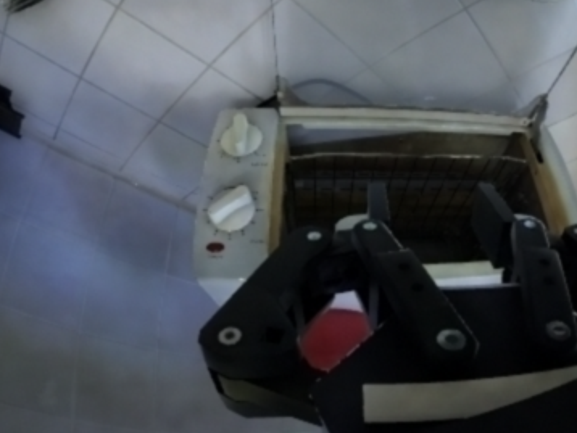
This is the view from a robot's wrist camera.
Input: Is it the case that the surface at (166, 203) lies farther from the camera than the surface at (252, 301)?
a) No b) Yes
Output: b
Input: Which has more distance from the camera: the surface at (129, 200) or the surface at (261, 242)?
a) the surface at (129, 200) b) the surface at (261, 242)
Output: a
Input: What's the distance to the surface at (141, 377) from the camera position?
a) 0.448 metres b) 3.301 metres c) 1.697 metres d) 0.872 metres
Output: a
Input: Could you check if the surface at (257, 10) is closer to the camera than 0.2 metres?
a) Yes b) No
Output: b
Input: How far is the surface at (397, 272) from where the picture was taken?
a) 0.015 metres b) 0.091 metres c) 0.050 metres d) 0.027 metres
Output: b
